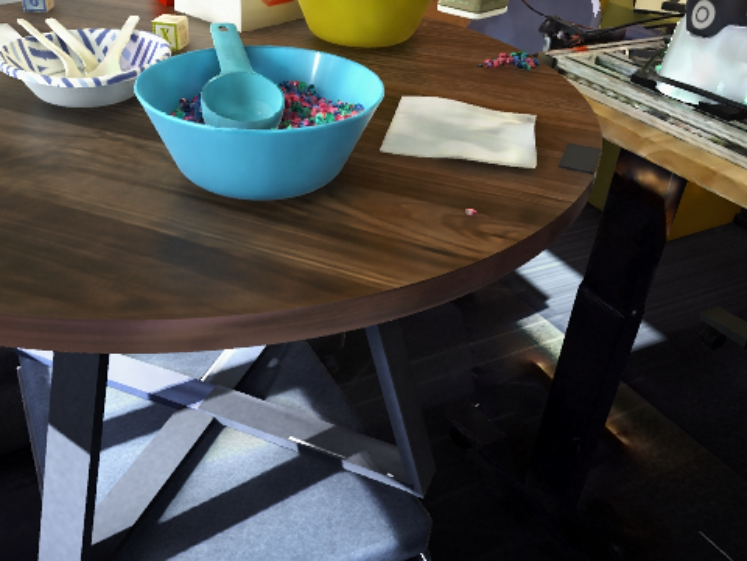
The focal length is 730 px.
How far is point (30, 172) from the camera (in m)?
0.537
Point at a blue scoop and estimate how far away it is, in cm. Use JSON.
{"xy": [251, 106], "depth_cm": 55.3}
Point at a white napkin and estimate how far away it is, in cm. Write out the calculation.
Pixel: (417, 119)
Endpoints: (390, 123), (535, 137)
Size in pixels = √((535 - 390)² + (137 - 123)²) = 146 px
Actual size ≈ 12.1 cm
Distance = focal length × actual size / size in pixels = 730 × 12.1 / 146 = 60.5 cm
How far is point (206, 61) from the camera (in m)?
0.573
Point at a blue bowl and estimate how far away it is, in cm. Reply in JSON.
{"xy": [260, 153], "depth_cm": 45.7}
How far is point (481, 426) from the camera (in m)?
1.624
